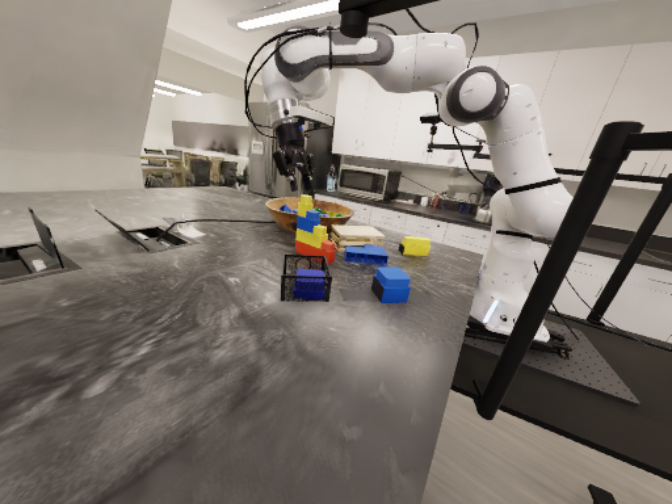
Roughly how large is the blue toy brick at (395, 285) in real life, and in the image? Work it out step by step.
Physical size ≈ 8.4 cm
Edges: (371, 285), (409, 285)
Apparent size = 409 - 371 = 38 px
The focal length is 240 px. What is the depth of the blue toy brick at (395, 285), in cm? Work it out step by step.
Depth = focal length × physical size / apparent size = 240 × 8.4 / 38 = 53.1 cm
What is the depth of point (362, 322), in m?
0.464
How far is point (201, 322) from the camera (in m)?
0.411
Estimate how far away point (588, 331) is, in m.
0.841
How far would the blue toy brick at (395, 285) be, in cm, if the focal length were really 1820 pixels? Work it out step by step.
Depth = focal length × physical size / apparent size = 1820 × 8.4 / 38 = 402.3 cm
